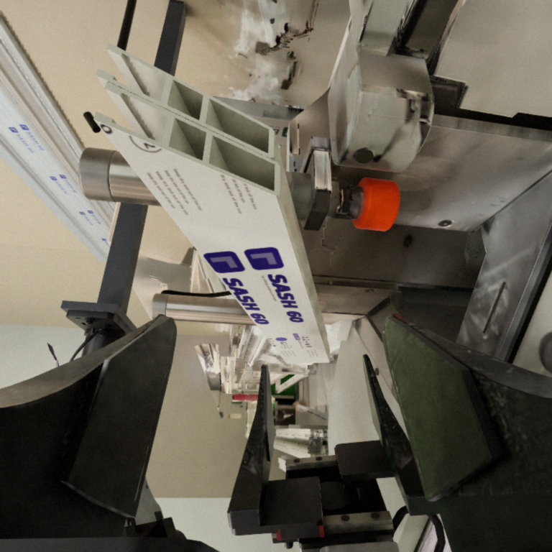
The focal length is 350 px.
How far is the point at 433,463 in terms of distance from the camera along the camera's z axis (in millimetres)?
105

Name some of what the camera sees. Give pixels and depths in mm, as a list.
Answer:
- white window profile [210,187]: 155 mm

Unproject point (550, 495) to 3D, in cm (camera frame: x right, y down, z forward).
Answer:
(5.0, 4.0, 6.4)

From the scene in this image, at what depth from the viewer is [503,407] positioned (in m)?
0.075

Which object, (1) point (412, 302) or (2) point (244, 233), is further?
(1) point (412, 302)

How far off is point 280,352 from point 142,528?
0.273 meters

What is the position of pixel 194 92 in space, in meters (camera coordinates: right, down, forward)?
(-0.036, -0.082, 0.157)

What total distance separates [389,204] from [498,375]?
174 mm

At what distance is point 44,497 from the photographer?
2.76 inches

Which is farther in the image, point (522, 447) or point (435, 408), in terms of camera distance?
point (435, 408)

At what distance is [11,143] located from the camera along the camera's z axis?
4.791 ft

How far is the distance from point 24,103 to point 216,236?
4.979 ft

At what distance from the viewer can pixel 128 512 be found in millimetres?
103

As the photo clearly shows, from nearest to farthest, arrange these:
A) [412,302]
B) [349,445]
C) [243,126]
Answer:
1. [243,126]
2. [349,445]
3. [412,302]

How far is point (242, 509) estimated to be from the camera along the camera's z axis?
0.756ft

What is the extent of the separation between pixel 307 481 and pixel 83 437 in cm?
23.7

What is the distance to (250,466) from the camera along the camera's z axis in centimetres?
26.3

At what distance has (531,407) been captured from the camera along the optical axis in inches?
2.63
